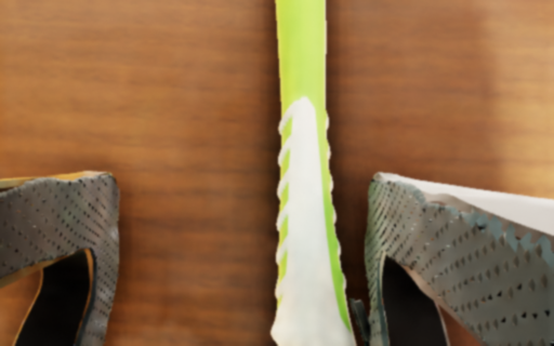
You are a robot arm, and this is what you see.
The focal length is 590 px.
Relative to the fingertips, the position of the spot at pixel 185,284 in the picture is lower.
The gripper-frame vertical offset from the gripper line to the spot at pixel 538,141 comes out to 0.7 cm up.
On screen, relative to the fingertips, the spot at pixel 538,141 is higher.
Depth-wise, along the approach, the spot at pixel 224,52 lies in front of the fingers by 2.1 cm.
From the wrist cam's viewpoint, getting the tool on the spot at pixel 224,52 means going up.
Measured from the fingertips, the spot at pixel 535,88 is 5.3 cm away.
